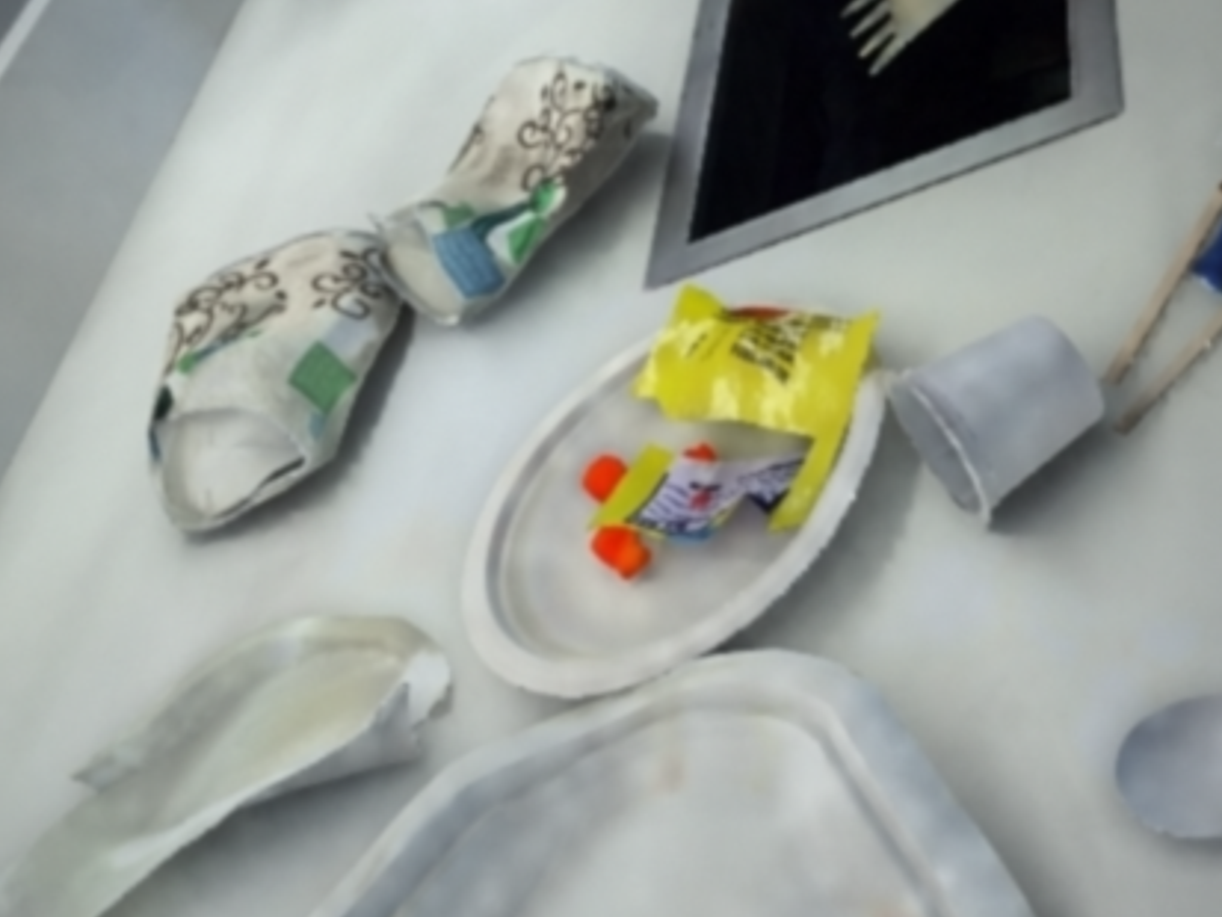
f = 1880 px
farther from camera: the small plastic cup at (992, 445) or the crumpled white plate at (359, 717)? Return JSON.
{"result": "crumpled white plate"}
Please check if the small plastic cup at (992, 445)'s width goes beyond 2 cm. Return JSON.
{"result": true}
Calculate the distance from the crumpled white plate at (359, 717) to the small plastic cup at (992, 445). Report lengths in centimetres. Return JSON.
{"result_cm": 23.7}
